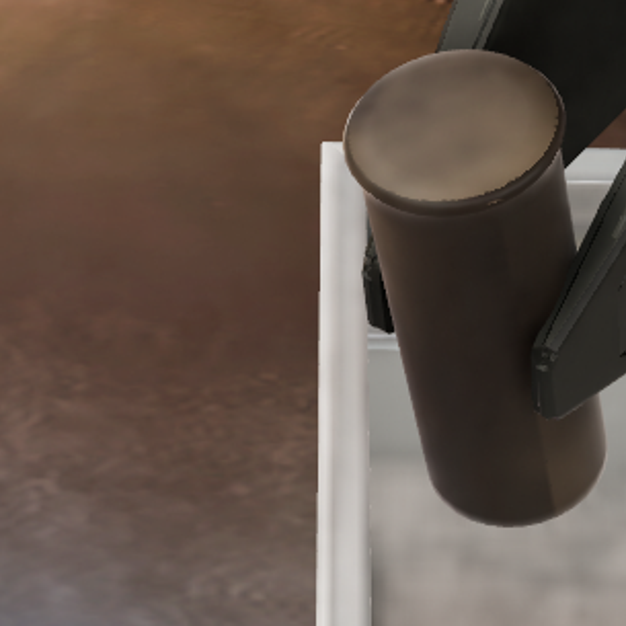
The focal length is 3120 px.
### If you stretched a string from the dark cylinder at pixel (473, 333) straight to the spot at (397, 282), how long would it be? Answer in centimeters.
Roughly 1.1 cm.

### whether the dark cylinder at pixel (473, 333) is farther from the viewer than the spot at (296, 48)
No.

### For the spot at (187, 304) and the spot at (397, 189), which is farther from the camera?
The spot at (187, 304).

